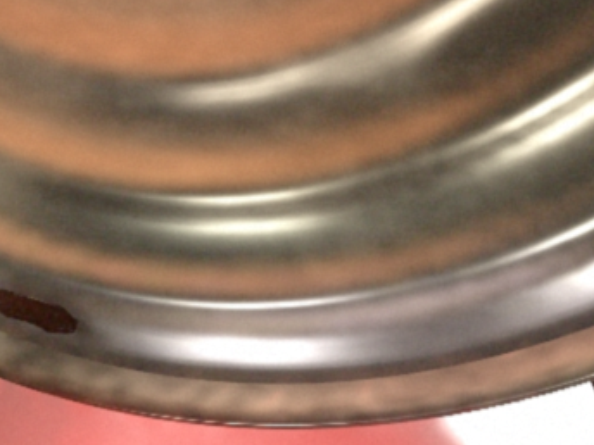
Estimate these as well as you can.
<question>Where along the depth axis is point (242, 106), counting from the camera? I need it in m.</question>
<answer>0.065 m</answer>
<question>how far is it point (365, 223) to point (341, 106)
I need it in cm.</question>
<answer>1.0 cm</answer>
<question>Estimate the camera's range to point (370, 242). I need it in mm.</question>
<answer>66 mm</answer>
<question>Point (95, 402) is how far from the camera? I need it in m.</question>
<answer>0.072 m</answer>
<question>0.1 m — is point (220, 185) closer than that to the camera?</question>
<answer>yep</answer>
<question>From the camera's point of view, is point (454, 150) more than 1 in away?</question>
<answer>yep</answer>
